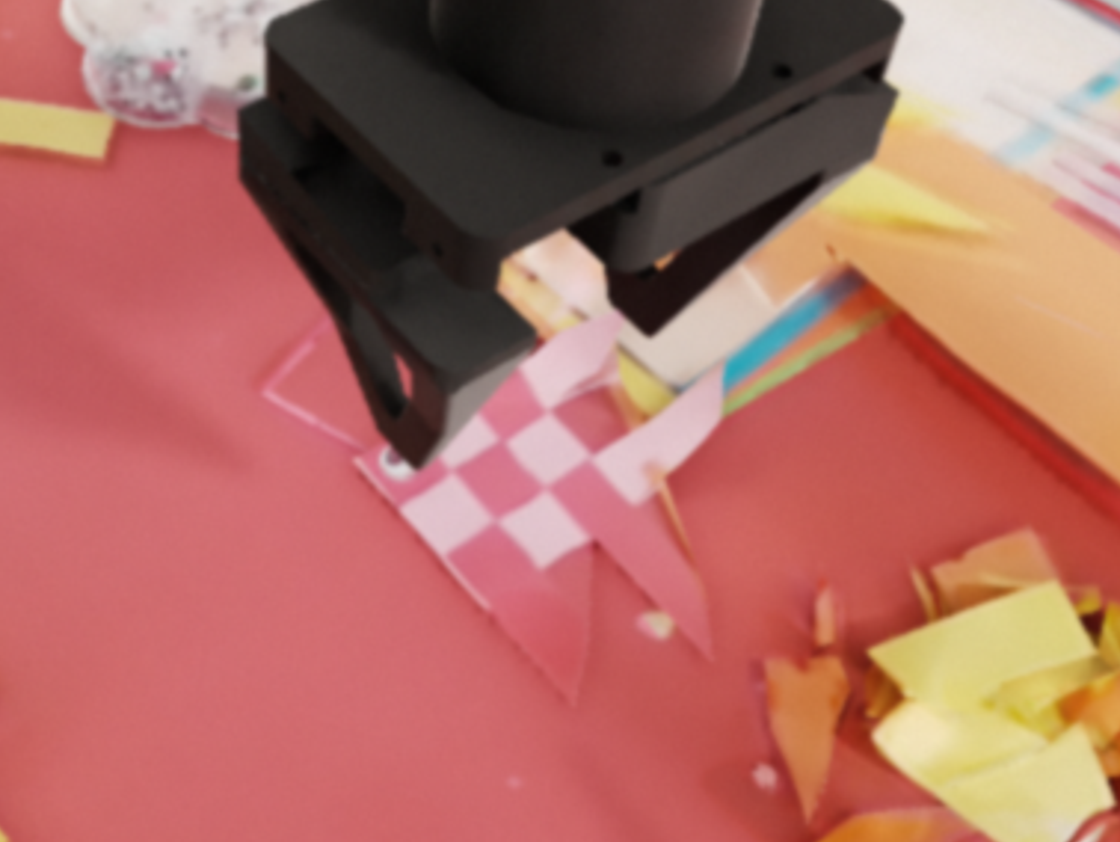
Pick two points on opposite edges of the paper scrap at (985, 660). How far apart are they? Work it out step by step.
Real size: about 4.3 cm
Endpoints: (904, 694), (1081, 621)
Apparent size = sqrt((1081 - 904)^2 + (694 - 621)^2) = 191 px
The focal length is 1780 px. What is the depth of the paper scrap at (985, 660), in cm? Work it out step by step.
Depth = focal length * real size / apparent size = 1780 * 4.3 / 191 = 40.1 cm
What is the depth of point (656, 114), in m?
0.298
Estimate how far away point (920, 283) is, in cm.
46.4
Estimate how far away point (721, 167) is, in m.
0.313
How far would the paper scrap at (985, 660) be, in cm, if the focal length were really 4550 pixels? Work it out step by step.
Depth = focal length * real size / apparent size = 4550 * 4.3 / 191 = 102.4 cm
